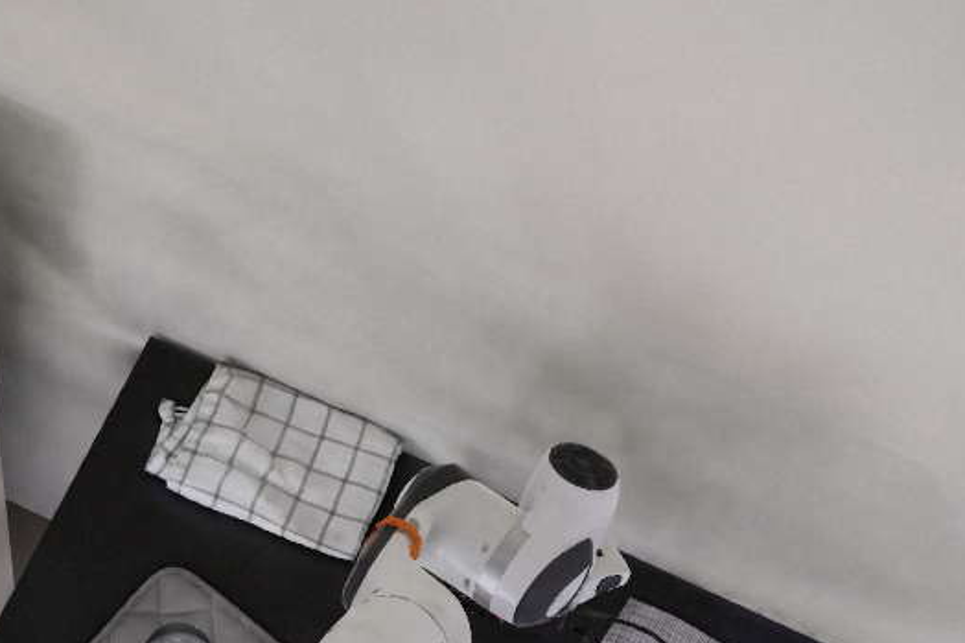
Do you know how wide the white checked towel is?
Options: 7 centimeters | 31 centimeters | 62 centimeters | 15 centimeters
15 centimeters
What is the longest dimension of the white checked towel?
Options: 9 centimeters | 42 centimeters | 25 centimeters | 15 centimeters
25 centimeters
